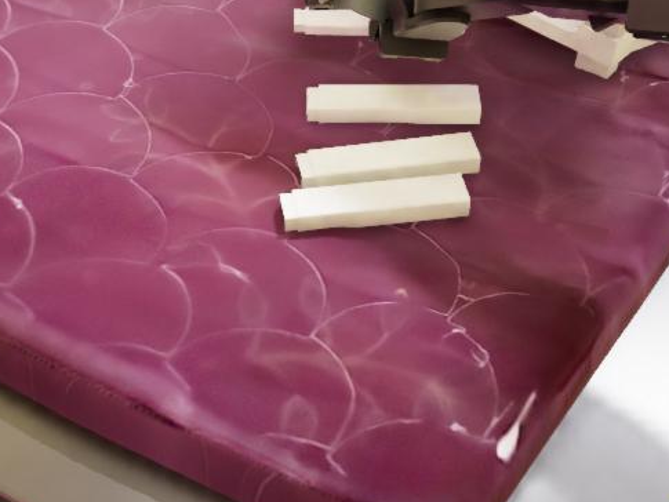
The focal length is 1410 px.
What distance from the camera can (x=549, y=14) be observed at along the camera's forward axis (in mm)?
1168

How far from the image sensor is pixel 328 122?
1313 millimetres

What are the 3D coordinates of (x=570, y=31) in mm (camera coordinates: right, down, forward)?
(226, -211, 1355)

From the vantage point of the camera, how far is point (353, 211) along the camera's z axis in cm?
120.2

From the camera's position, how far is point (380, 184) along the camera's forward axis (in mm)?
1227

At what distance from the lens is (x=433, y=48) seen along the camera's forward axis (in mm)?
1291

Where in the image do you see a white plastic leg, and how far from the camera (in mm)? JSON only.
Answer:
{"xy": [386, 109], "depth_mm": 1305}

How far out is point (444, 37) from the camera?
4.137 feet

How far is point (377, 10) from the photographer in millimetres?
1272

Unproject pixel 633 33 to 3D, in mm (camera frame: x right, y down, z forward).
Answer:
(228, -166, 1078)

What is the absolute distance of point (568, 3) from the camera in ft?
3.66
